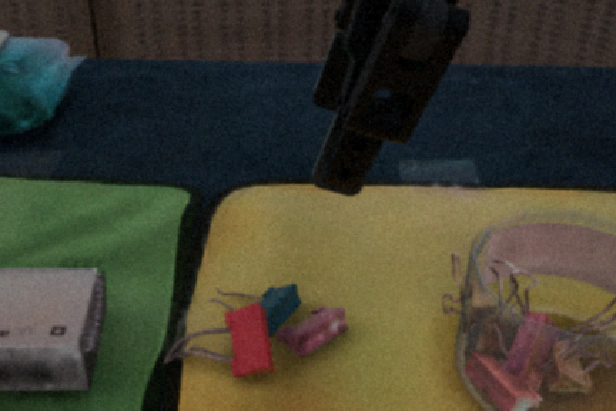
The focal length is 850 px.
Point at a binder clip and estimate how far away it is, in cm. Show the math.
Location: (258, 353)
Opposite edges: (168, 353), (269, 336)
Size in the image = √((269 - 168)² + (353 - 336)²) = 102 px
Physical size ≈ 4.9 cm
Depth = focal length × physical size / size in the image = 850 × 4.9 / 102 = 40.8 cm
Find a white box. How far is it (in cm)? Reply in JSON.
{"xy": [12, 331], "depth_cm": 39.3}
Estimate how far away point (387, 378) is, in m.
0.407
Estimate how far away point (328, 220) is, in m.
0.515
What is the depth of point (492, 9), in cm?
114.9
